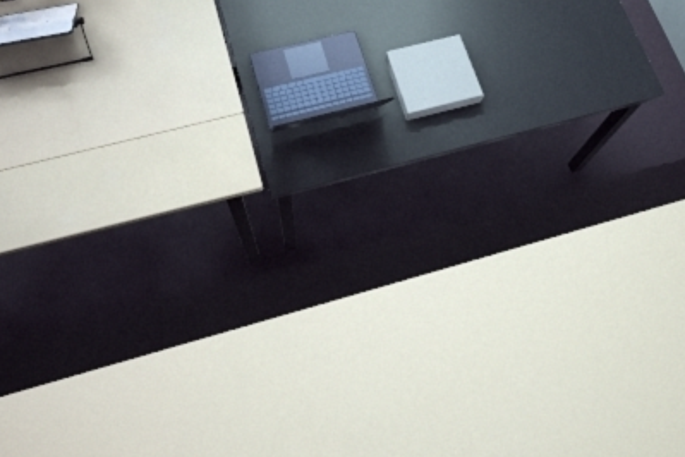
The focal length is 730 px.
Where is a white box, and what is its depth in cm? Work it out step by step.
Pixel: (445, 81)
Endpoints: (394, 86), (471, 67)
Span in the image = √((471 − 394)² + (86 − 67)²) = 79 px
Real span ≈ 22.4 cm
Distance = focal length × real span ÷ span in the image = 730 × 22.4 ÷ 79 = 207.0 cm
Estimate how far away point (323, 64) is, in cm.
204.2
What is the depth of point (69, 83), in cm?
185.0
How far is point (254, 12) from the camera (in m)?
2.109
